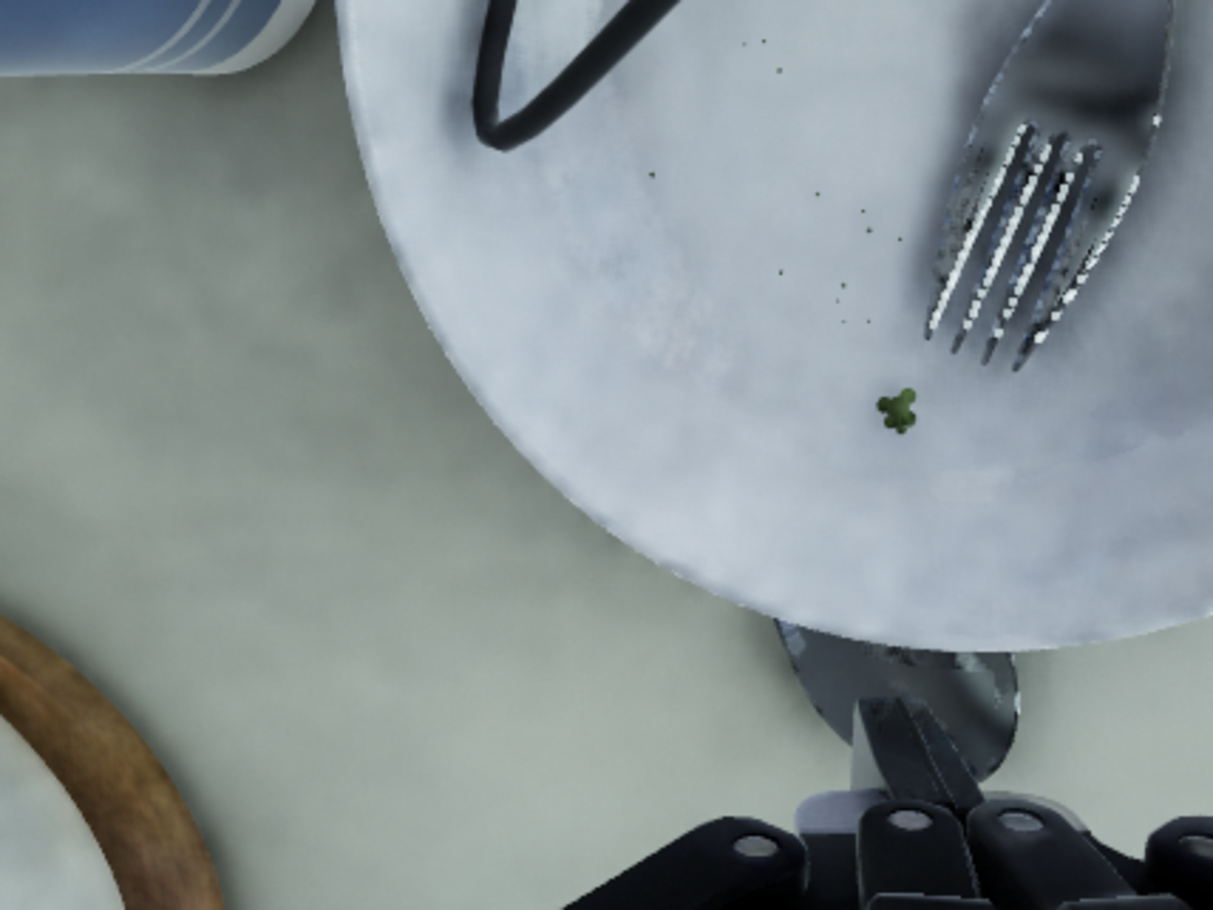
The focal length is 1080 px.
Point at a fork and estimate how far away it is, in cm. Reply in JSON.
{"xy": [1123, 32], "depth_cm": 16.0}
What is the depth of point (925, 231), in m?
0.188
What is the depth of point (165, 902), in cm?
27.5
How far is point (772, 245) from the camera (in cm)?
19.2
